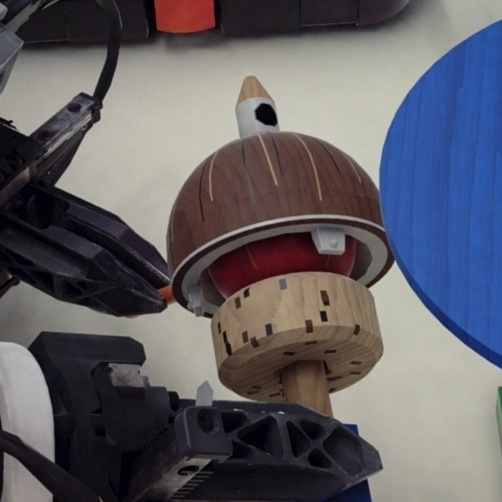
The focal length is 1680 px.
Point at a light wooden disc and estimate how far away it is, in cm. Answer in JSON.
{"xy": [331, 322], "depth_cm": 48.2}
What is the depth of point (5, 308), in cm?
75.9
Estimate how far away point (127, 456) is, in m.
0.422
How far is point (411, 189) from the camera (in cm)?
35.3
